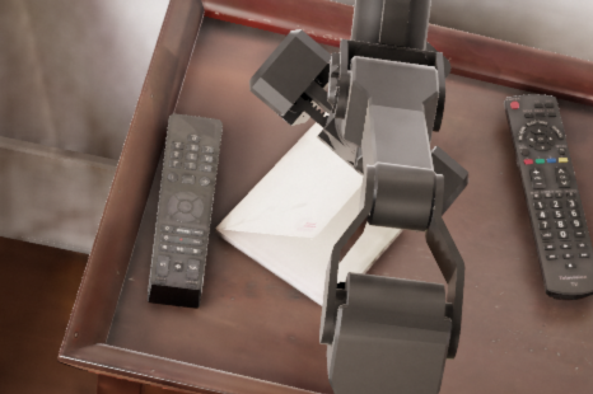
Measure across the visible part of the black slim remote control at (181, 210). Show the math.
Actual size ≈ 4.5 cm
Endpoints: (157, 207), (211, 214)
Size in pixels = √((211 - 157)² + (214 - 207)²) = 54 px
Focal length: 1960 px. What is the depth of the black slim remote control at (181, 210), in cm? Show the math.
Distance from the camera = focal length × actual size / size in pixels = 1960 × 4.5 / 54 = 163.3 cm
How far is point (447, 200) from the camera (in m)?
1.56
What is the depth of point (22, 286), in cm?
237.9
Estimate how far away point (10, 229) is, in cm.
239.5
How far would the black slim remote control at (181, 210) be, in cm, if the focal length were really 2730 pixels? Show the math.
Distance from the camera = focal length × actual size / size in pixels = 2730 × 4.5 / 54 = 227.5 cm
